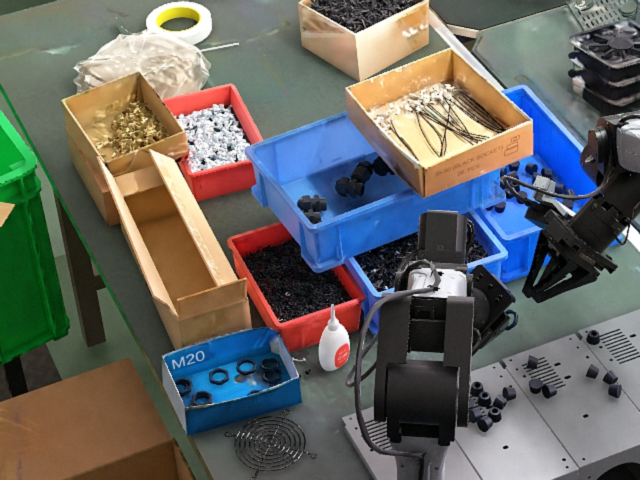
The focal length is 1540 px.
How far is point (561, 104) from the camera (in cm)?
245.8
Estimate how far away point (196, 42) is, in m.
2.631
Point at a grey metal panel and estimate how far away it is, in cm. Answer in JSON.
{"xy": [604, 445], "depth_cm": 192.2}
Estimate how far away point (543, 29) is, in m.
2.616
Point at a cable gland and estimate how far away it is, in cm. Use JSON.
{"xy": [349, 186], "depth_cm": 216.3}
